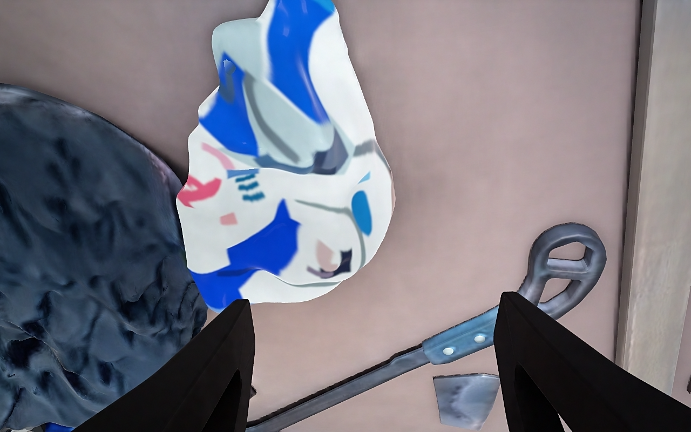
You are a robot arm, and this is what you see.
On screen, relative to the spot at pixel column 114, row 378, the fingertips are higher.
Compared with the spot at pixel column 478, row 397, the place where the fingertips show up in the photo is higher.
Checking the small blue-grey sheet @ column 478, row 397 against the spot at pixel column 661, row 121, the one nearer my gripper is the spot at pixel column 661, row 121.
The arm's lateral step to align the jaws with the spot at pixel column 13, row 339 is 182 mm to the left.
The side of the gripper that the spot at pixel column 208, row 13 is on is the left.
